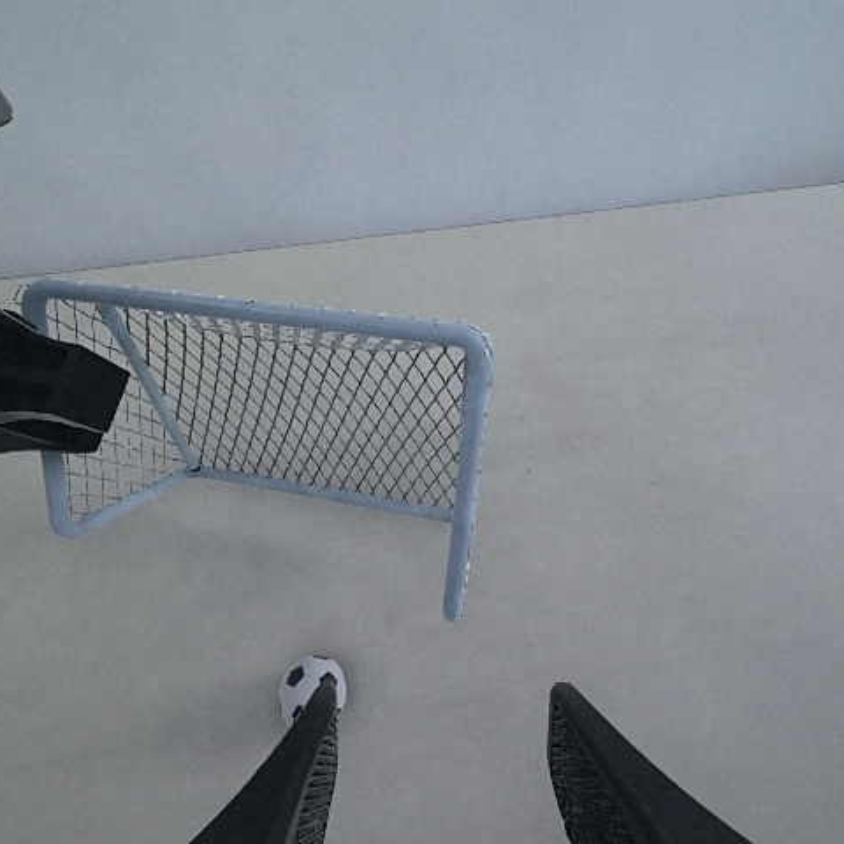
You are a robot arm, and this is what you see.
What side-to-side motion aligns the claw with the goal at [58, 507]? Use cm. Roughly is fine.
17cm to the left

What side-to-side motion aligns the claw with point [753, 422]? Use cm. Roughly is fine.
26cm to the right

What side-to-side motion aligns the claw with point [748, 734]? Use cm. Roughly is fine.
17cm to the right

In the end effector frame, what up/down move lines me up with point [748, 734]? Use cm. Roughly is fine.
10cm down

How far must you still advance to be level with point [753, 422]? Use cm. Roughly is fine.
about 24cm

